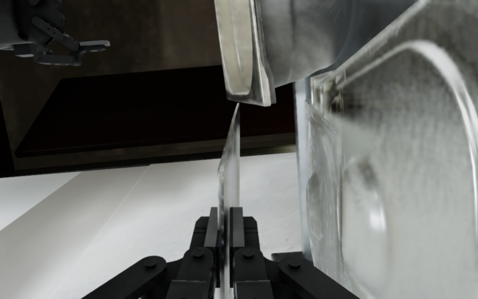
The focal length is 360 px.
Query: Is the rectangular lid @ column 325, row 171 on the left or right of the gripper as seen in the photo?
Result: Right
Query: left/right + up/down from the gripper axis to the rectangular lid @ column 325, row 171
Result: 9.3 cm to the right; 4.4 cm down
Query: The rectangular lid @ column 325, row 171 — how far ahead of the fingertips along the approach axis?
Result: 17.0 cm
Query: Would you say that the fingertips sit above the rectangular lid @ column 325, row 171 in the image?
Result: No
